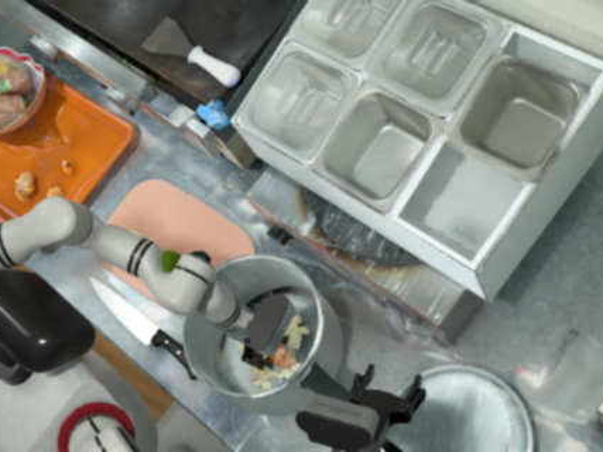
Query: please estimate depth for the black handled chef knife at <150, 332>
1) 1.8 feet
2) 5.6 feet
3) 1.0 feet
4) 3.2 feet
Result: 2
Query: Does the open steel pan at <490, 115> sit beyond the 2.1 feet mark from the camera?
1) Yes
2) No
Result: 1
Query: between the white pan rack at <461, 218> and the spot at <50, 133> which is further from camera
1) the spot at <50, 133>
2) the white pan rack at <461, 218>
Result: 1
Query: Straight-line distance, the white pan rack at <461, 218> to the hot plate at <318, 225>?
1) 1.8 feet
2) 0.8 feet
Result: 2
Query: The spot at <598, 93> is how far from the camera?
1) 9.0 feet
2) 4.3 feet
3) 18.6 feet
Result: 2
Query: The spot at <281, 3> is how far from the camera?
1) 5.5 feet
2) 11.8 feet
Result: 1
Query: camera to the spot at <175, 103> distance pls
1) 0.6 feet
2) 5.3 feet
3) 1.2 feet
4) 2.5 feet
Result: 2
